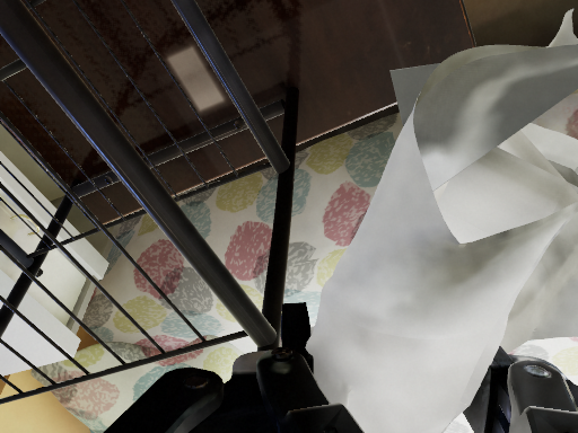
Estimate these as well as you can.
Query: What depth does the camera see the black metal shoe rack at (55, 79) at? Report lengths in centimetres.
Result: Depth: 21.9 centimetres.
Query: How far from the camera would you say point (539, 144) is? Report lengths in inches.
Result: Roughly 5.8 inches from the viewpoint.
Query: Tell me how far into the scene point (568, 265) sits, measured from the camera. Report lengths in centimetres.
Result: Looks like 14.5 centimetres.
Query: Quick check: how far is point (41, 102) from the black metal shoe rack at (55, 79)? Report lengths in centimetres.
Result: Around 41.2 centimetres.
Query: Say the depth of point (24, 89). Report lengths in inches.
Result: Estimated at 22.8 inches.
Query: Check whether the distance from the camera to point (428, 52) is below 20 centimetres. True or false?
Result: False.
